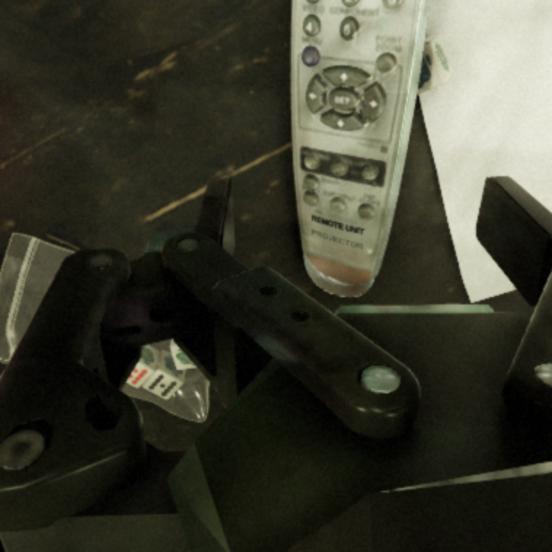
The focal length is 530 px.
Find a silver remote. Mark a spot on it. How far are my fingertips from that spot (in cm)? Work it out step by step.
Where the fingertips would meet: pixel (352, 191), depth ~ 17.2 cm
Silver remote: pixel (366, 130), depth ~ 19.4 cm
Ahead = object depth - fingertip depth = 19.4 - 17.2 = 2.2 cm
Right of the fingertips ~ 0.8 cm
Down from the fingertips ~ -2.4 cm
Total distance = sqrt(ahead**2 + right**2 + down**2) = sqrt(2.2**2 + 0.8**2 + (-2.4)**2) = 3.4 cm
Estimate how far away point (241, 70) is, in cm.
20.9
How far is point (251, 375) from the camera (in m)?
0.105
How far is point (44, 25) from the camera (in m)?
0.200
